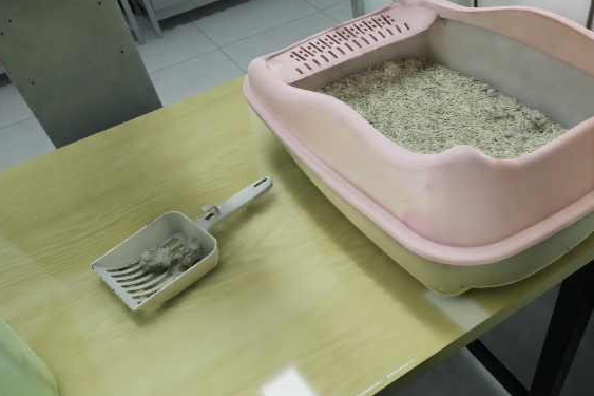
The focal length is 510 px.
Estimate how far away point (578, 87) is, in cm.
59.6
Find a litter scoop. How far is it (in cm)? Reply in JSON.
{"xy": [156, 229], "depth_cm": 60.3}
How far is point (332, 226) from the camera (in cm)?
60.5
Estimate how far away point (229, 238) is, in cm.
60.8
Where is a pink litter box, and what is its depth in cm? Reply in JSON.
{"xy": [552, 64], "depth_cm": 61.5}
